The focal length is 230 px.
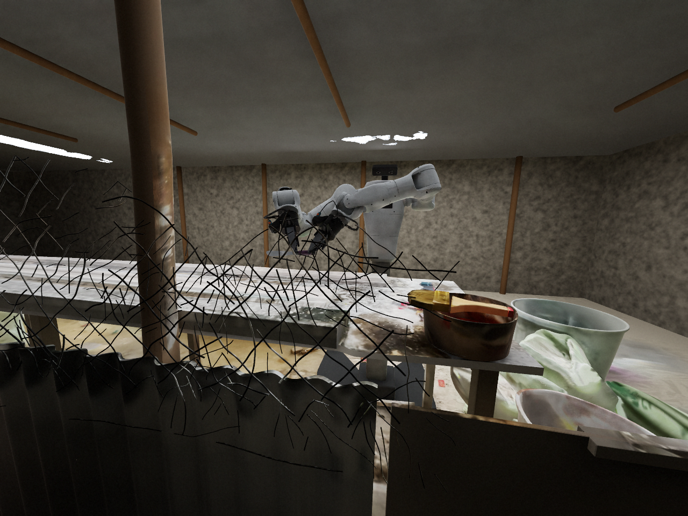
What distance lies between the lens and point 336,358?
1.708 meters

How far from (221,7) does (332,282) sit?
136.4 cm

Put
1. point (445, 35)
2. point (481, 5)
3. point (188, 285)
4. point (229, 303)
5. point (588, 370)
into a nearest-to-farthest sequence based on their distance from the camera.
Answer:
point (229, 303), point (188, 285), point (588, 370), point (481, 5), point (445, 35)

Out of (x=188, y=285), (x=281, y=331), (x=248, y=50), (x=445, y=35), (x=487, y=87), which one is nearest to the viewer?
(x=281, y=331)

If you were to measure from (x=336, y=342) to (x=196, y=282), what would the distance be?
619mm

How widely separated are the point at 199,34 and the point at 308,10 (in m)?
0.617

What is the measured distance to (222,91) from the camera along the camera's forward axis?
1778 mm

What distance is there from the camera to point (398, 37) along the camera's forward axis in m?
1.232

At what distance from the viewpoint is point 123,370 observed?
0.418m

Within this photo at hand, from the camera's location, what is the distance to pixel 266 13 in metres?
1.101

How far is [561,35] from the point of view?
1194mm

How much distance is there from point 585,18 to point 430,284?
1.476m

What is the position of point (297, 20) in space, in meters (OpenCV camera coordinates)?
(-0.226, -1.154, 1.136)

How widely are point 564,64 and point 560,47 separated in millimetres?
199

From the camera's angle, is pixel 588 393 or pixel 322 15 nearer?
pixel 588 393

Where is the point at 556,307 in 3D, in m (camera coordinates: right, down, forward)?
(1.378, 0.319, 1.517)

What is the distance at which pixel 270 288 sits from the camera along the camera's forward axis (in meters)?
0.757

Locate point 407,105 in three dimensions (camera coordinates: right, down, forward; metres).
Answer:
(0.524, -1.258, 1.925)

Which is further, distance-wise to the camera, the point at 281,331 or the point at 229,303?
the point at 229,303

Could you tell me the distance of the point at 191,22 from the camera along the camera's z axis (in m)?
1.163

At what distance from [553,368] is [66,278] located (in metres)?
1.865

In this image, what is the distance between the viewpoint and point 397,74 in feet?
5.030

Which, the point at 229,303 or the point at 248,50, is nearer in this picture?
the point at 229,303
